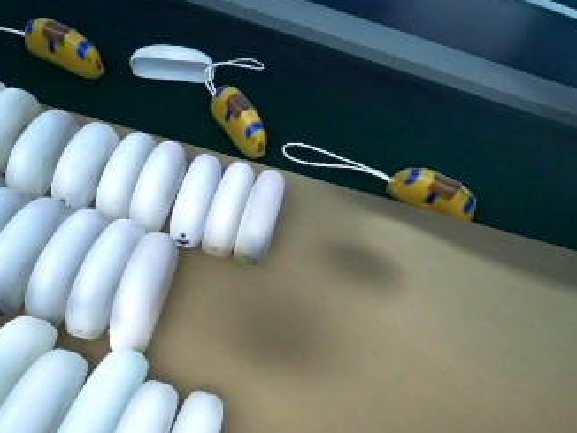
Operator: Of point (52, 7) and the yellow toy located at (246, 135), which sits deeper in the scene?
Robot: Point (52, 7).
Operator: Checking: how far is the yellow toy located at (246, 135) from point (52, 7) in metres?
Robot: 0.340 m.
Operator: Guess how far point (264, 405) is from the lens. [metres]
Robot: 0.272 m.
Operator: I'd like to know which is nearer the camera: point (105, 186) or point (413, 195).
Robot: Point (105, 186).
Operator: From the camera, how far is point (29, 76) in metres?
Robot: 0.449 m.
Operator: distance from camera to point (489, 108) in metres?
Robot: 0.618 m.
